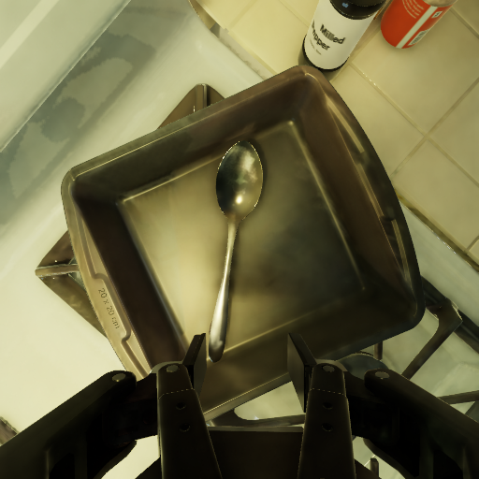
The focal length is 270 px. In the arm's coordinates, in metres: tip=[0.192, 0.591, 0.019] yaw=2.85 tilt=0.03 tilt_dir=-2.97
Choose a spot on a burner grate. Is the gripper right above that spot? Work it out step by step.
Burner grate: at (432, 296)
Spot straight below the gripper: (241, 305)
Offset right in the image ≈ 0.195 m
Offset up in the image ≈ 0.004 m
Image right, in the arm's axes = (cos(yaw), sin(yaw)) = (cos(2.85), sin(2.85)) = (-0.958, 0.287)
Image up, in the arm's axes = (-sin(yaw), cos(yaw)) = (-0.287, -0.958)
Move = offset right × image right + offset up × image up = 0.195 × (-0.958, 0.287) + 0.004 × (-0.287, -0.958) = (-0.188, 0.052) m
Target = tip + move = (0.192, 0.591) + (-0.188, 0.052) = (0.004, 0.643) m
Distance to move = √((-0.188)² + 0.052²) = 0.195 m
Lined up (within 0.02 m)? 0.195 ≥ 0.02, so no
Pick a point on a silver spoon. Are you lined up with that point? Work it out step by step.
Silver spoon: at (230, 194)
Spot straight below the gripper: (241, 305)
Offset right in the image ≈ -0.010 m
Offset up in the image ≈ 0.102 m
Image right, in the arm's axes = (cos(yaw), sin(yaw)) = (cos(2.85), sin(2.85)) = (-0.958, 0.287)
Image up, in the arm's axes = (-sin(yaw), cos(yaw)) = (-0.287, -0.958)
Move = offset right × image right + offset up × image up = -0.010 × (-0.958, 0.287) + 0.102 × (-0.287, -0.958) = (-0.020, -0.101) m
Target = tip + move = (0.192, 0.591) + (-0.020, -0.101) = (0.172, 0.490) m
Distance to move = √((-0.020)² + (-0.101)²) = 0.103 m
Lined up (within 0.02 m)? 0.103 ≥ 0.02, so no
